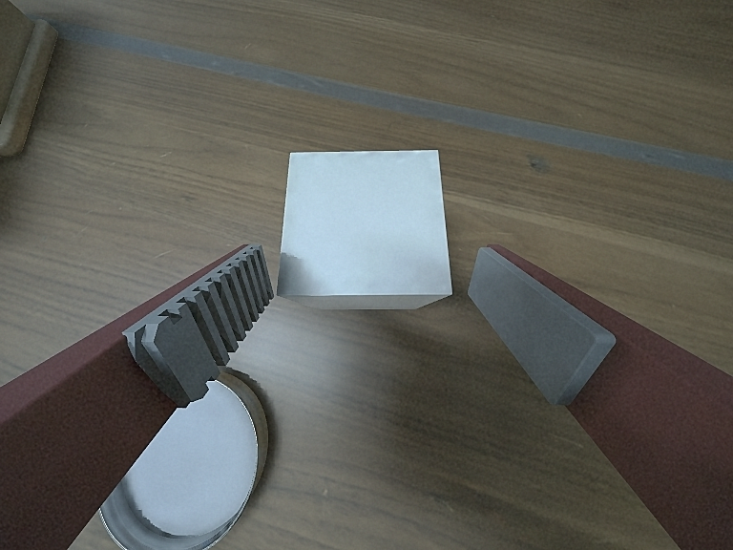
**Question:** Up or down, in the image from the gripper's camera, to point the fingers at the spot at pixel [225, 74]? Format: JSON
**Answer:** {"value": "up"}

**Question:** Distance from the end of the fingers to the white box located at [345, 251], please. (Unit: mm) Format: JSON
**Answer:** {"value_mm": 16}

**Question:** sideways + vertical offset from gripper axis to the spot at pixel [631, 75]
(Unit: mm) Format: JSON Use signs: + is right and down.
**Answer:** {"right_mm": 231, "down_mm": -101}

**Question:** Would the gripper still be short of the spot at pixel [225, 74] after advancing 90 millimeters in the direction it points? Format: JSON
**Answer:** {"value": true}

**Question:** To line the tool tip up with the spot at pixel [703, 158], do you move up or down in the image? Format: JSON
**Answer:** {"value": "up"}

**Question:** If the gripper were to line up with the spot at pixel [225, 74], would it shift left or right? Format: JSON
**Answer:** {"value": "left"}

**Question:** Is the gripper going to be short of the spot at pixel [631, 75] even after moving 80 millimeters in the direction it points? Format: JSON
**Answer:** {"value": true}

**Question:** how far is the spot at pixel [703, 158] off the gripper centerline, left or right? (Unit: mm) Format: JSON Use signs: + is right.
**Answer:** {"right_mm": 262}

